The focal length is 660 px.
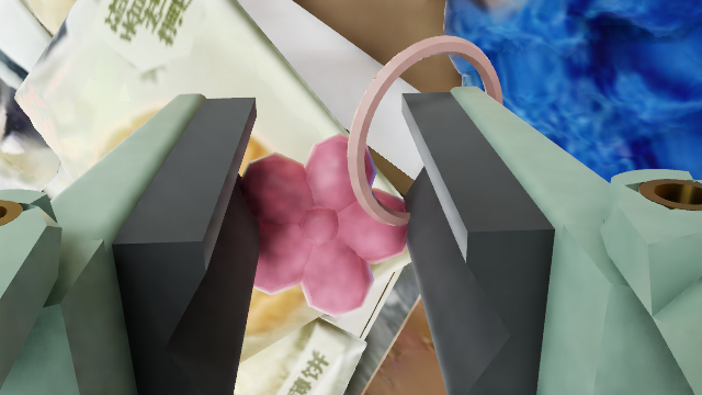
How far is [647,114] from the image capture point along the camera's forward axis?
0.643ft

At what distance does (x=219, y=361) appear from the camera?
6.7cm

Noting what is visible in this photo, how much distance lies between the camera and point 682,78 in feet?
0.608

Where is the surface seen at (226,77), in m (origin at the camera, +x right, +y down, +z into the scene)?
(-0.034, -0.033, 0.179)

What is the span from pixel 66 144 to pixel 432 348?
0.199 m

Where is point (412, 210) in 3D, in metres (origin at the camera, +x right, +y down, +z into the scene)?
(0.009, 0.002, 0.101)

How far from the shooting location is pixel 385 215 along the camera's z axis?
97 mm

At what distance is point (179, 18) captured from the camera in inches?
7.06

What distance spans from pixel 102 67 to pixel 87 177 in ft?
0.455

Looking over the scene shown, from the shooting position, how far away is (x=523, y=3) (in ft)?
0.661

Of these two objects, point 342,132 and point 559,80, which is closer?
point 342,132

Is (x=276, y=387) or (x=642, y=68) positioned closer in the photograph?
(x=642, y=68)

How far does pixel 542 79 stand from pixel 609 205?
0.167 meters

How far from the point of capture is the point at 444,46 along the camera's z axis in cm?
9.1

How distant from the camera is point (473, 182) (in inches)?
2.61

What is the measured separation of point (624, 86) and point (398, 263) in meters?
0.085

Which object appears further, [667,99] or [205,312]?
[667,99]
